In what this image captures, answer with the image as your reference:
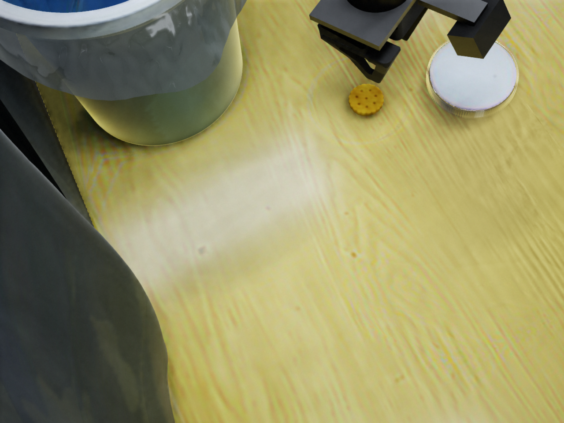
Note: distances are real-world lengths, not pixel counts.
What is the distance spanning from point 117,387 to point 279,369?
8.93 inches

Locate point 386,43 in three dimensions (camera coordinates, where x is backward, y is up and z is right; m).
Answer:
(-0.670, 0.134, 0.084)

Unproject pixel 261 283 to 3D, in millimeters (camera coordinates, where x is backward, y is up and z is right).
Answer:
(-761, -66, -19)

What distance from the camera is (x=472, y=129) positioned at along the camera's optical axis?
2.623 feet

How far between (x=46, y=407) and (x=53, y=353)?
53 mm

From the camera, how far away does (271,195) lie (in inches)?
31.22

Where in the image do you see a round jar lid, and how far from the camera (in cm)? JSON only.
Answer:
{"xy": [464, 79], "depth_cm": 80.7}

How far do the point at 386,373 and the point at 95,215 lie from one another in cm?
31.2

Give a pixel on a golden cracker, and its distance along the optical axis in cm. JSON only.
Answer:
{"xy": [366, 102], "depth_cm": 81.5}

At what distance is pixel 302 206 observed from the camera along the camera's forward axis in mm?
786

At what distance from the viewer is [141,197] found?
80.5 cm

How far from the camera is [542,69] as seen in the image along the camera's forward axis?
0.82 m

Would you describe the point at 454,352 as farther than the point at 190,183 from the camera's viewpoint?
No

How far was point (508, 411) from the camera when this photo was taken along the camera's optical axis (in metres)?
0.70

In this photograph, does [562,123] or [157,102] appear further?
[562,123]

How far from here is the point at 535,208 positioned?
0.76m

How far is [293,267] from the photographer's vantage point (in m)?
0.76

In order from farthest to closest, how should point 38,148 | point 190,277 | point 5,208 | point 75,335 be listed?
point 190,277, point 38,148, point 75,335, point 5,208

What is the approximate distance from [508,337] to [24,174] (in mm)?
460
